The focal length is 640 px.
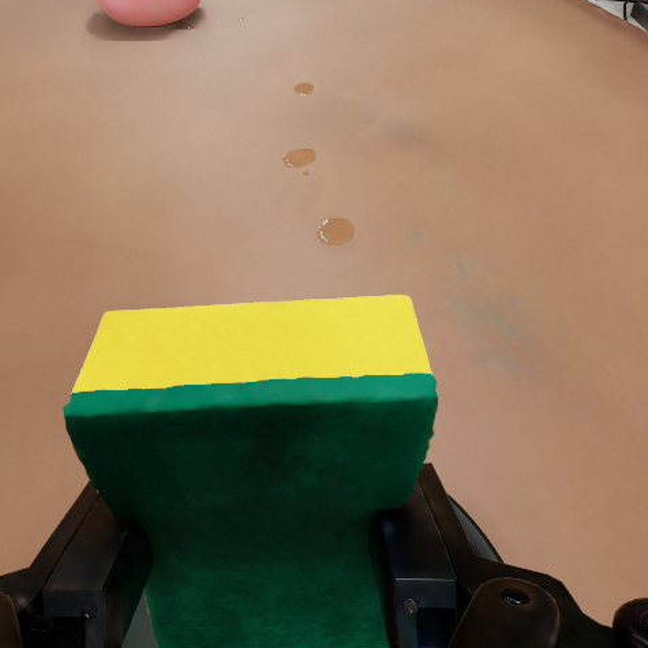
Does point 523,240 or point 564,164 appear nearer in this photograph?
point 523,240

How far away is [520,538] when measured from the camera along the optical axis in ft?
0.901

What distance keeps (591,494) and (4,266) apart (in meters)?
0.338

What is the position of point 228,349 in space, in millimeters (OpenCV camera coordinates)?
(-19, 4, 127)

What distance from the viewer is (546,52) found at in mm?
599

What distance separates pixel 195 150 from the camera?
1.562 feet

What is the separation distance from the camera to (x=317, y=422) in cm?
12.1

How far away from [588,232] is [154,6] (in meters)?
0.484

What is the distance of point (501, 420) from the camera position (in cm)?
31.2

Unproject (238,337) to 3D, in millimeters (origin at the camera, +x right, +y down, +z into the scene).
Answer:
(-18, 2, 130)

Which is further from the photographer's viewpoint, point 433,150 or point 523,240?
point 433,150

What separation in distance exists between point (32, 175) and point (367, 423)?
1.386 feet

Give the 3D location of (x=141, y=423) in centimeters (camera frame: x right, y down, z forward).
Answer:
(-3.4, 1.7, 11.8)

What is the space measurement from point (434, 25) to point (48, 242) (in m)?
0.473

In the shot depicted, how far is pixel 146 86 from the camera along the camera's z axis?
21.86 inches

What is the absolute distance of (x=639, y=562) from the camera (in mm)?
270

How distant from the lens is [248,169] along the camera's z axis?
1.500 feet

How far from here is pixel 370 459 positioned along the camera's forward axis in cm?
12.9

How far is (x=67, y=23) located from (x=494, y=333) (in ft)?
2.008

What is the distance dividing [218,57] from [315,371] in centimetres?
56.1
